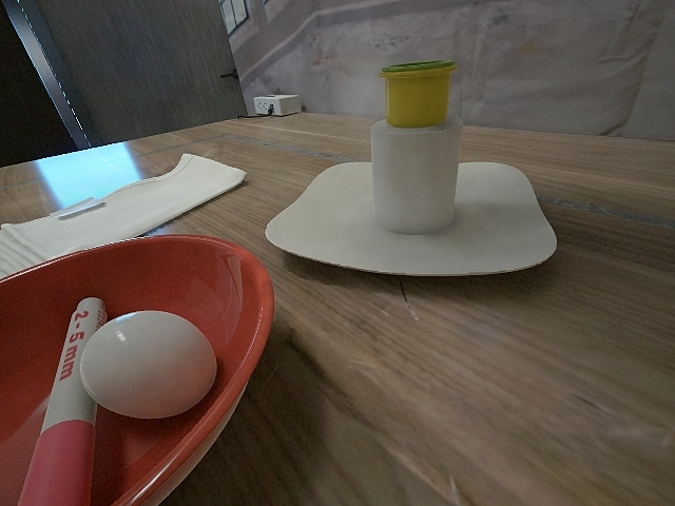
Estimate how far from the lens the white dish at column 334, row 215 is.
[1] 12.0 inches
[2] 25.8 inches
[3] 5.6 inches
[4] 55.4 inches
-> 1
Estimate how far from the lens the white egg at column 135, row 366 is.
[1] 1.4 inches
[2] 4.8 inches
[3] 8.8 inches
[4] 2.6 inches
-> 2
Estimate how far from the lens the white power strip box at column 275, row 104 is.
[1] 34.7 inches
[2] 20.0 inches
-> 1
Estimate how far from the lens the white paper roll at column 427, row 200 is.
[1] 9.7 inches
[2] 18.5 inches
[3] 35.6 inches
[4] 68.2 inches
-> 1
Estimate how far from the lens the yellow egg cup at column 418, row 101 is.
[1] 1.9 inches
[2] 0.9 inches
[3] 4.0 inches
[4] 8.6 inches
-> 4
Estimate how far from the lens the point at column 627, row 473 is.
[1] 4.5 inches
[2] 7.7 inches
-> 1
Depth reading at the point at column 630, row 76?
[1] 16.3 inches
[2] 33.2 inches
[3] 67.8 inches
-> 1
